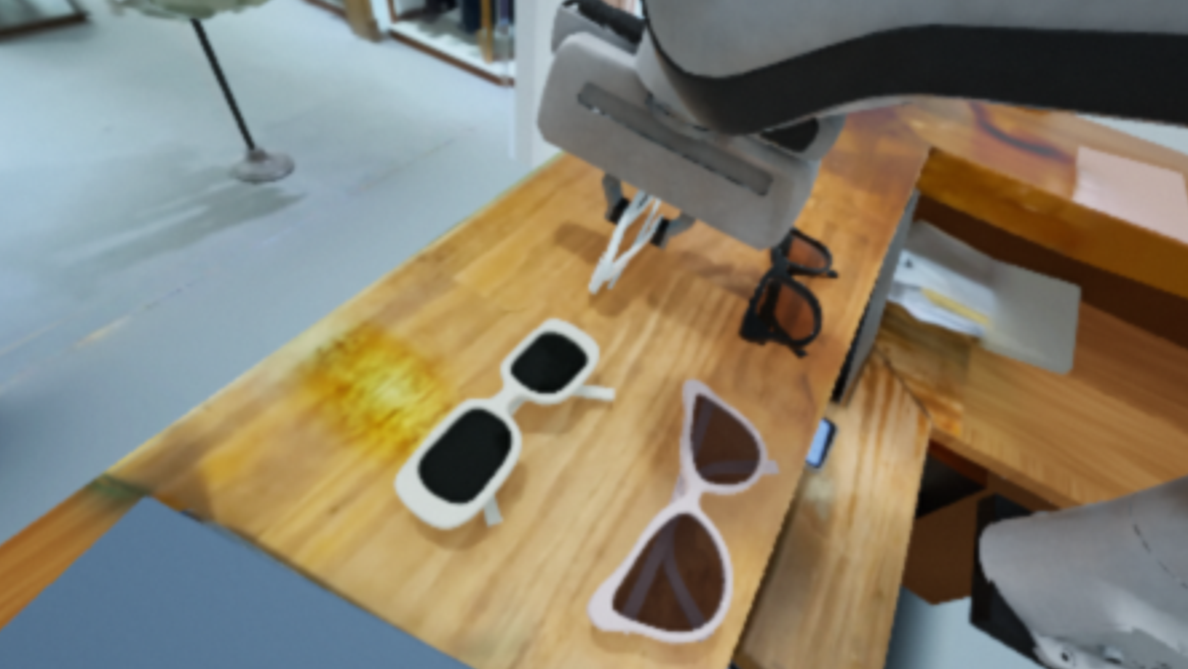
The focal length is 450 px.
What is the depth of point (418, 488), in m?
0.236
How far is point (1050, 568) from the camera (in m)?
0.451
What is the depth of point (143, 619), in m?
0.190
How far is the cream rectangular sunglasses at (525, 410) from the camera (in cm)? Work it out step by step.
Physical size ≈ 15.4 cm
Edges: (425, 521), (591, 339)
Apparent size = √((591 - 425)² + (521 - 339)²) = 246 px
Distance from the camera = focal length · physical size / apparent size = 450 · 15.4 / 246 = 28.2 cm
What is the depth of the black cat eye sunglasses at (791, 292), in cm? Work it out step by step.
Physical size ≈ 5.0 cm
Edges: (759, 279), (818, 303)
Apparent size = √((818 - 759)² + (303 - 279)²) = 64 px
Distance from the camera = focal length · physical size / apparent size = 450 · 5.0 / 64 = 35.2 cm
